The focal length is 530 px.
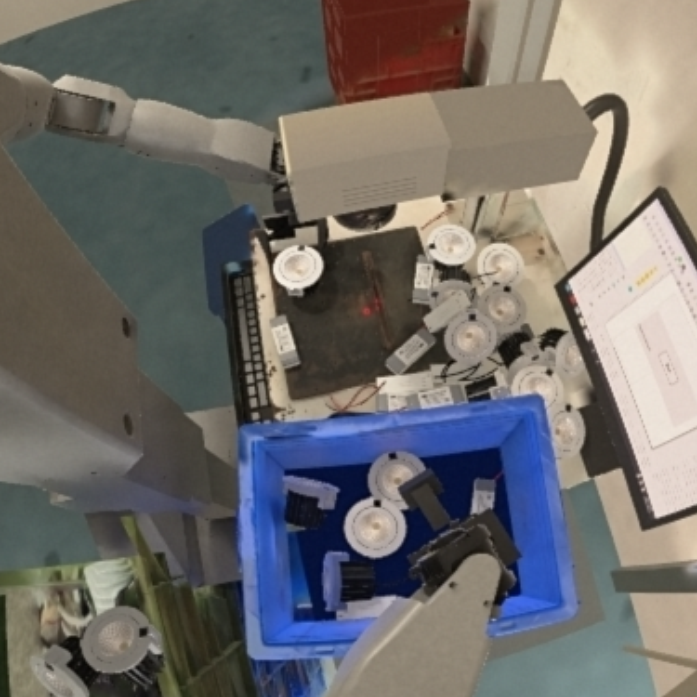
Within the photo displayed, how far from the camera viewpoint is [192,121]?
0.861 meters

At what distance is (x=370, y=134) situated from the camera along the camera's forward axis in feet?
1.848

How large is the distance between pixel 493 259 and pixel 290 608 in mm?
677

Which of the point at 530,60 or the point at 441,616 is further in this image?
the point at 530,60

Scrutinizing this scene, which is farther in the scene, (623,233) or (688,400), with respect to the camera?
(623,233)

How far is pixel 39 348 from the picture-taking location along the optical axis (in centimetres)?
39.0

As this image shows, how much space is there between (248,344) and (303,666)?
0.829m

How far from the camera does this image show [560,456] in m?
0.769

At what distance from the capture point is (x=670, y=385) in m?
0.635

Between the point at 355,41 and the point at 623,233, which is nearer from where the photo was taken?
the point at 623,233

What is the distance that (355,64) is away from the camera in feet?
6.125

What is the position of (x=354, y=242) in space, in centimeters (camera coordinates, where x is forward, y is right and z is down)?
(101.5, 1.0, -20.5)

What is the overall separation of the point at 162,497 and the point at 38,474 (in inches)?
9.75

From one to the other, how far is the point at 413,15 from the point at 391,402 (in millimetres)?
1577

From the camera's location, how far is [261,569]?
0.611 meters

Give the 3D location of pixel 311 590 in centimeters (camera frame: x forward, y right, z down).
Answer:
(77.8, -6.2, 38.0)

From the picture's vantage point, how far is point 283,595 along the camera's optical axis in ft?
2.346
